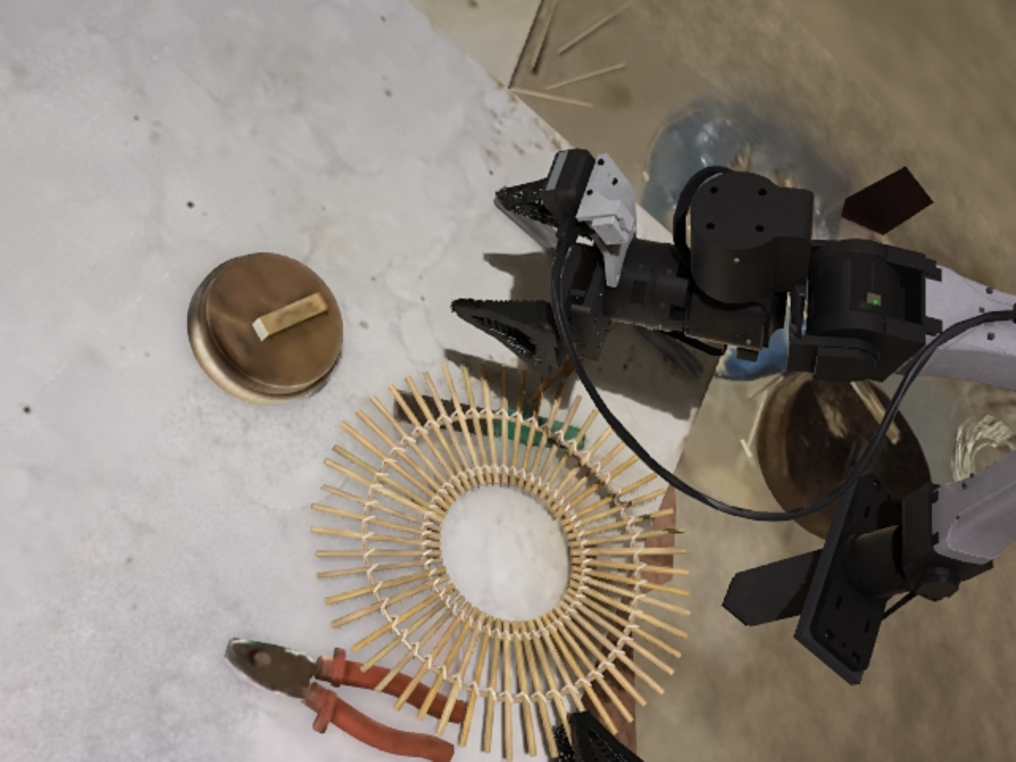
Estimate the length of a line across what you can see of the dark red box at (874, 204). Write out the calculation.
Actual size ~ 6.8 cm
Opposite edges: (865, 187), (889, 231)
Size in the image = sqrt((889 - 865)**2 + (231 - 187)**2) = 50 px
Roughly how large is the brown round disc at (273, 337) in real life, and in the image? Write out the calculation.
Actual size ~ 11.6 cm
Opposite edges: (209, 273), (320, 384)
Size in the image = sqrt((320 - 209)**2 + (384 - 273)**2) = 157 px
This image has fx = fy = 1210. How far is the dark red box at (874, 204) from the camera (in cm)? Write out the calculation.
Depth = focal length * actual size / size in the image = 1210 * 6.8 / 50 = 164.6 cm
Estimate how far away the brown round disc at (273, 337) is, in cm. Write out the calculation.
Depth = focal length * actual size / size in the image = 1210 * 11.6 / 157 = 89.4 cm
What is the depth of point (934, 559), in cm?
105.0
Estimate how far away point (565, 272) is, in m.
0.780
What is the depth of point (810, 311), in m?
0.767
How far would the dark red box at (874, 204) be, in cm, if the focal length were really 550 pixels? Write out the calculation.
Depth = focal length * actual size / size in the image = 550 * 6.8 / 50 = 74.8 cm
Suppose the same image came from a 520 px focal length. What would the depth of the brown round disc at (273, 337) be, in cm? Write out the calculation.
Depth = focal length * actual size / size in the image = 520 * 11.6 / 157 = 38.4 cm
